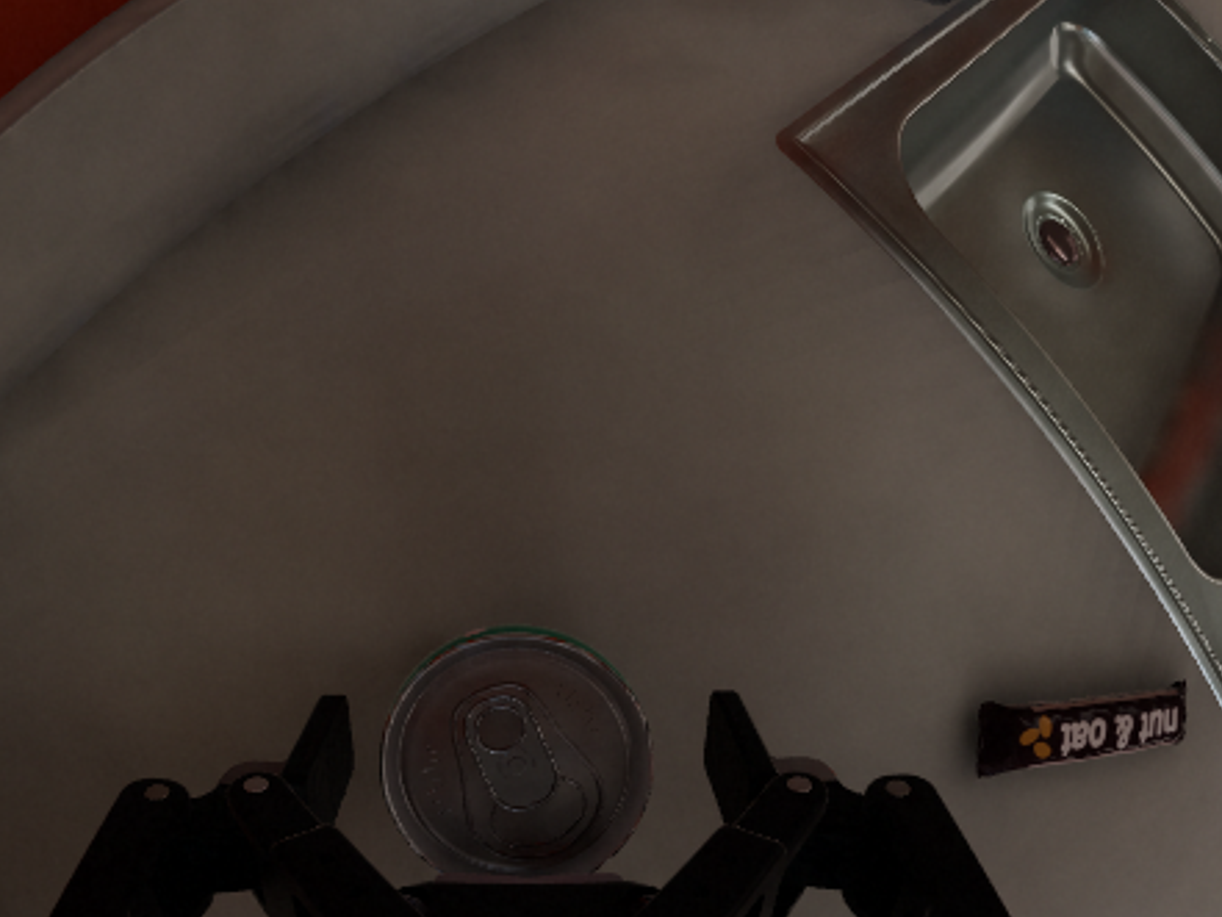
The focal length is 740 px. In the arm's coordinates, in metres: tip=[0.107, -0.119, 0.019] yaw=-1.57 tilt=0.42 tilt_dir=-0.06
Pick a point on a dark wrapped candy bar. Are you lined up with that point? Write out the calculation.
Dark wrapped candy bar: at (1129, 727)
Where the gripper would land: (523, 689)
Offset right in the picture ≈ 0.246 m
Offset up in the picture ≈ -0.039 m
Picture right, in the arm's axes = (cos(yaw), sin(yaw)) = (cos(-1.57), sin(-1.57)) = (0.001, -1.000)
Picture up, in the arm's axes = (-sin(yaw), cos(yaw)) = (1.000, 0.001)
Move = offset right × picture right + offset up × picture up = 0.246 × (0.001, -1.000) + (-0.039) × (1.000, 0.001) = (-0.039, -0.246) m
New position = tip + move = (0.107, -0.119) + (-0.039, -0.246) = (0.068, -0.365) m
Length of the move = √((-0.039)² + (-0.246)²) = 0.249 m
Lined up (within 0.02 m)? 0.249 ≥ 0.02, so no
